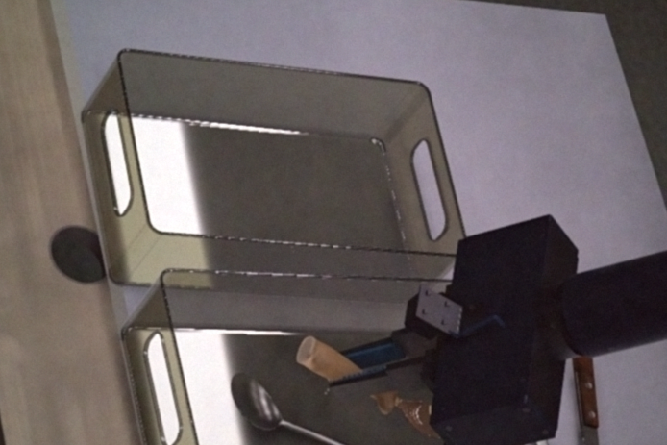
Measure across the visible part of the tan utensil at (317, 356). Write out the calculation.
True size ≈ 3.9 cm
Opposite edges: (300, 346), (347, 374)
Size in pixels = sqrt((347 - 300)^2 + (374 - 346)^2) = 55 px
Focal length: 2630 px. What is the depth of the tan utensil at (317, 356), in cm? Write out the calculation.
Distance from the camera = focal length * true size / size in pixels = 2630 * 3.9 / 55 = 186.5 cm
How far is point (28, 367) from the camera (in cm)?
180.8
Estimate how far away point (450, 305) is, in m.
1.773
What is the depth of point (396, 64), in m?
2.092
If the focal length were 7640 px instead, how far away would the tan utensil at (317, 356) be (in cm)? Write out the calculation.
Distance from the camera = focal length * true size / size in pixels = 7640 * 3.9 / 55 = 541.7 cm
